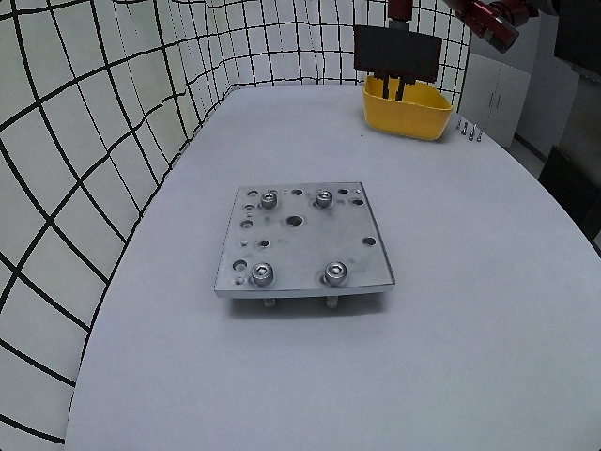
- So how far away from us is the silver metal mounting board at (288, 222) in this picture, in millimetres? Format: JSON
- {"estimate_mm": 199}
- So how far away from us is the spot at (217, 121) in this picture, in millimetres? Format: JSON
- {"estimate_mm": 478}
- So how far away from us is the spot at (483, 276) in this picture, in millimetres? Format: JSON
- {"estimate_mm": 190}
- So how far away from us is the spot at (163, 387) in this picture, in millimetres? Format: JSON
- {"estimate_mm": 134}
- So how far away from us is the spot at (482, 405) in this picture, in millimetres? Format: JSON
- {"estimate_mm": 113}
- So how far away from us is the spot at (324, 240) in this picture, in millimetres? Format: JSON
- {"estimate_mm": 184}
